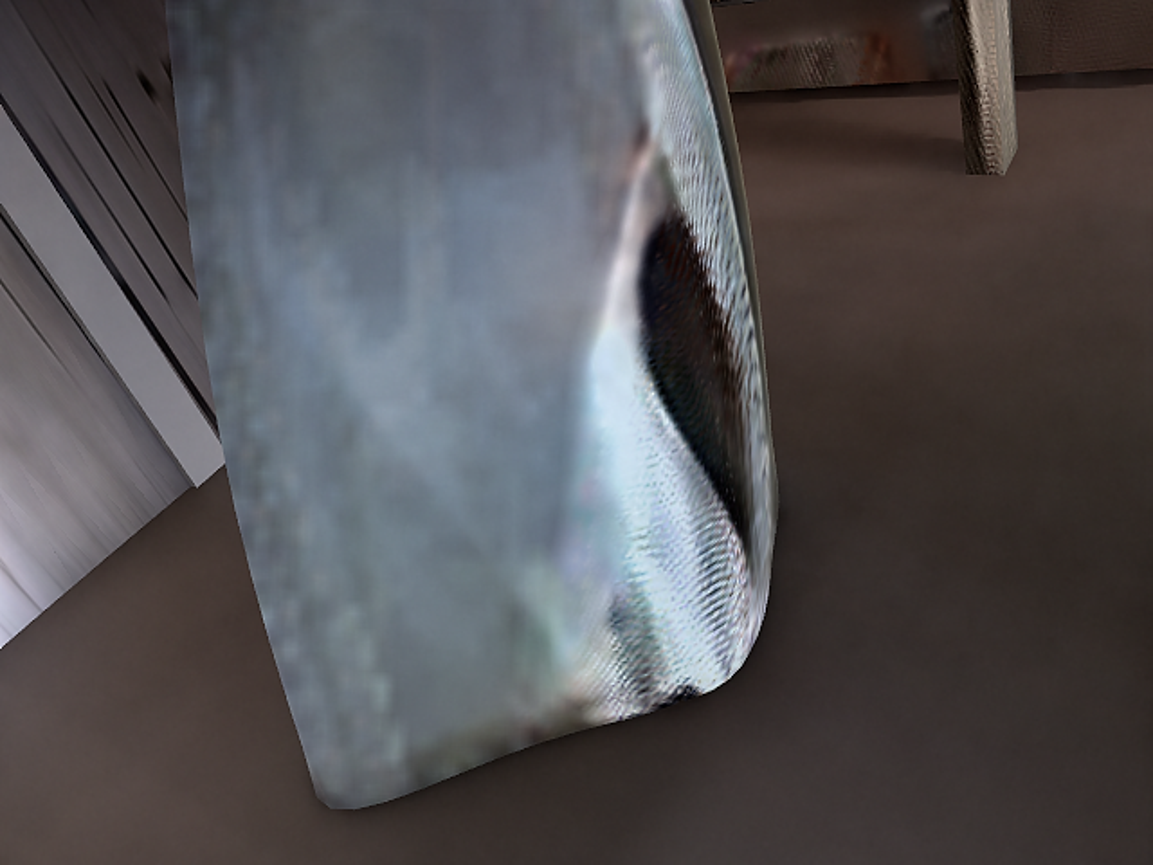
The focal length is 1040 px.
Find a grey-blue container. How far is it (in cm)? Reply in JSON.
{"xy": [454, 541], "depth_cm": 61.2}
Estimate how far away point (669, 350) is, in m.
0.588
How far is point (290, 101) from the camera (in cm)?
56.0
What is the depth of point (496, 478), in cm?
60.4
